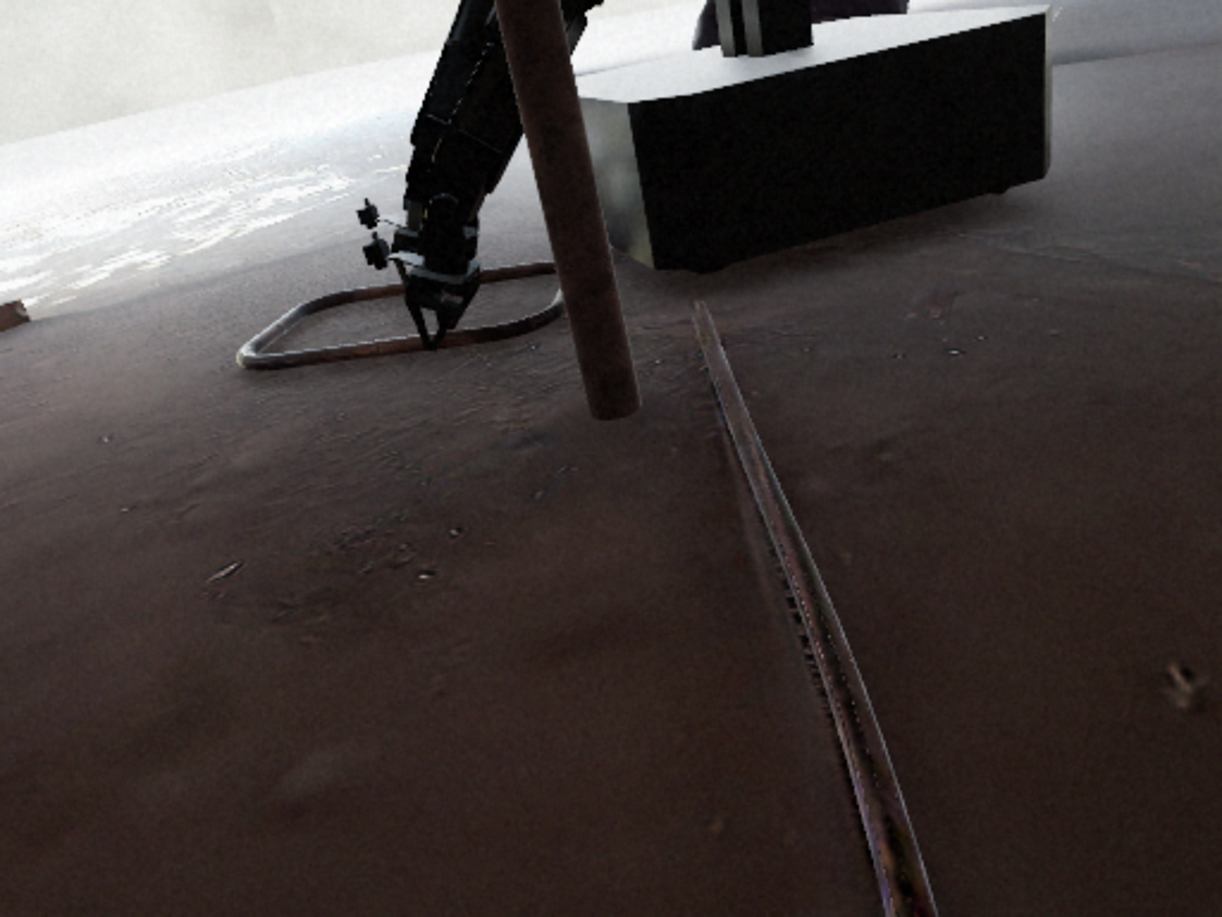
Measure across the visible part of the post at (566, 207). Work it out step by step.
Physical size: about 5.3 cm
Edge pixels: (544, 212), (601, 200)
Size in the image = sqrt((601 - 544)^2 + (212 - 200)^2) = 58 px
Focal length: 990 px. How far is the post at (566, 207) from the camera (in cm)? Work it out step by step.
Distance from the camera = focal length * physical size / size in the image = 990 * 5.3 / 58 = 90.5 cm
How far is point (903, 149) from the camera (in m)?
1.251
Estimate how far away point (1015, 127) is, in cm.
128.9
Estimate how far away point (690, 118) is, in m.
1.159
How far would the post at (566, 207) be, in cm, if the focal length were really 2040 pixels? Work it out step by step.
Distance from the camera = focal length * physical size / size in the image = 2040 * 5.3 / 58 = 186.4 cm
